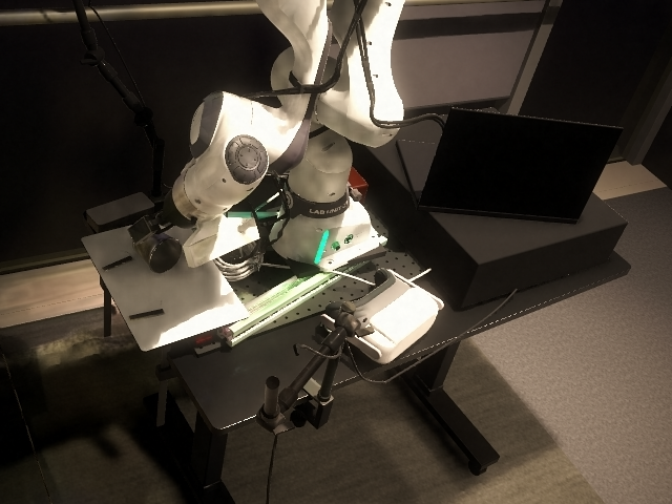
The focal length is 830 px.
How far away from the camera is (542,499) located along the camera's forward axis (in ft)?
7.516

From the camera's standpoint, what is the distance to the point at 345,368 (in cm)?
149.5

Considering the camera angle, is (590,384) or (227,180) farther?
(590,384)

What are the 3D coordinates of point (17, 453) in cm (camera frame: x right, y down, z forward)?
(-79.5, 50.2, 207.1)

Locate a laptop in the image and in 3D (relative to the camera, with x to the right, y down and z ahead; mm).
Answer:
(483, 160), at (285, -178, 1605)

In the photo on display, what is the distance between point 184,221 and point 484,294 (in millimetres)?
646

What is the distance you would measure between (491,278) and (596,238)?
0.292 meters

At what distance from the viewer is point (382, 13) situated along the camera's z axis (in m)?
1.322

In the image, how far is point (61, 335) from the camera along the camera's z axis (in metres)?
2.380

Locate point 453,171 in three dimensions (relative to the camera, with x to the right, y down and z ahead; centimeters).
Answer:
(22.8, -15.6, 161.4)

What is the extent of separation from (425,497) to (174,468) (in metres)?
0.667

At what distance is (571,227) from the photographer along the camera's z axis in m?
1.741

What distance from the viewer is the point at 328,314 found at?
1.523 metres

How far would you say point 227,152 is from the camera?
1192mm

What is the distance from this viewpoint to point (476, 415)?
2472 mm

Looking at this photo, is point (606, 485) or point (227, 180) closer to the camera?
point (227, 180)

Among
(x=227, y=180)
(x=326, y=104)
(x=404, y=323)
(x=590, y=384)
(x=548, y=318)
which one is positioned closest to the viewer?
(x=227, y=180)

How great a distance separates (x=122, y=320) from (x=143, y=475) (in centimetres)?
53.9
